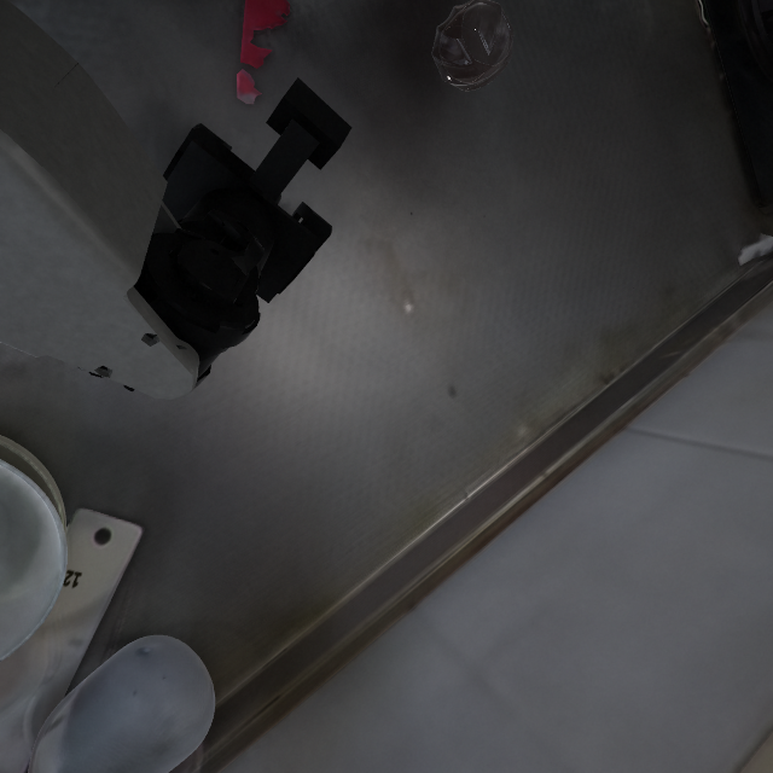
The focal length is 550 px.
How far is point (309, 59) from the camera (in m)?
0.482
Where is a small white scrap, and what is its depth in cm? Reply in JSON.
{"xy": [763, 242], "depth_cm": 74.0}
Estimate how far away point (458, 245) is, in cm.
56.2
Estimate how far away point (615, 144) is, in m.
0.631
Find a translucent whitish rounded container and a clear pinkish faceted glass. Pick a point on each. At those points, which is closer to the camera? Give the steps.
Translucent whitish rounded container: pixel (141, 701), depth ≈ 39.8 cm
Clear pinkish faceted glass: pixel (466, 62), depth ≈ 49.7 cm
Depths: 39.8 < 49.7
Answer: translucent whitish rounded container
